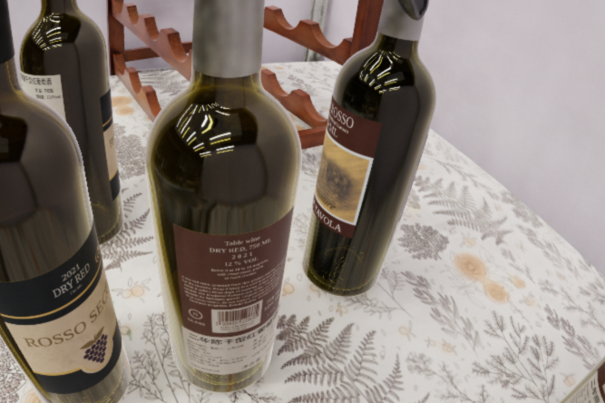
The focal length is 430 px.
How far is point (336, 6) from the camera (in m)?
0.881
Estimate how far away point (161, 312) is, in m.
0.342
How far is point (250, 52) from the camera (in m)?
0.163
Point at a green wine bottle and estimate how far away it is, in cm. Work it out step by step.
Position in the image: (381, 170)
Edge pixels: (326, 129), (420, 157)
Size in the image = √((420 − 326)² + (157 − 129)²) = 98 px
Physical size ≈ 7.1 cm
Distance from the camera = focal length × physical size ÷ size in the image = 430 × 7.1 ÷ 98 = 31.2 cm
